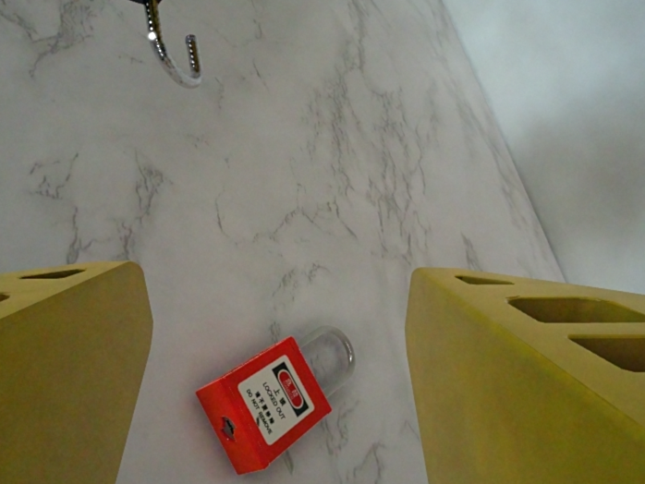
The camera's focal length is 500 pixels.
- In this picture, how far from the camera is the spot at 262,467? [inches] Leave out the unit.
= 7.4
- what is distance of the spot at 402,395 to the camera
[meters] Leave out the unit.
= 0.286
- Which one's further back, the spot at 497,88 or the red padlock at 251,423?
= spot at 497,88
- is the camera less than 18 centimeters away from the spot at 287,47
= No.
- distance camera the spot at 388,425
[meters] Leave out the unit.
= 0.269
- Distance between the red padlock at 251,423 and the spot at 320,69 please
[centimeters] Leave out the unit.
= 28.4
